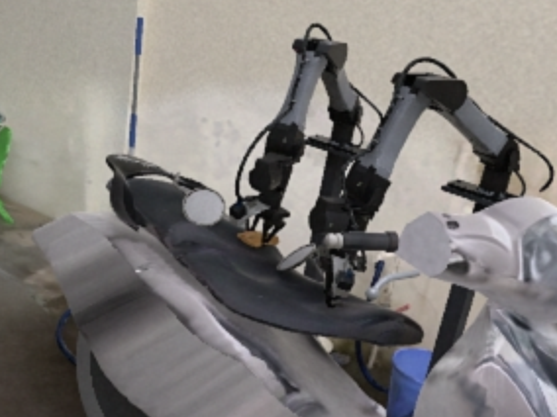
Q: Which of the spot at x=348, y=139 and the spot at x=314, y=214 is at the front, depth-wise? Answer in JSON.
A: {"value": "spot at x=314, y=214"}
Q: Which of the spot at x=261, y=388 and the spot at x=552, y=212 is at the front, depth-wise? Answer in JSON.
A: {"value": "spot at x=552, y=212"}
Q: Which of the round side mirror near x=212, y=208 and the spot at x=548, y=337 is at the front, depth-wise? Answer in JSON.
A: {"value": "spot at x=548, y=337"}
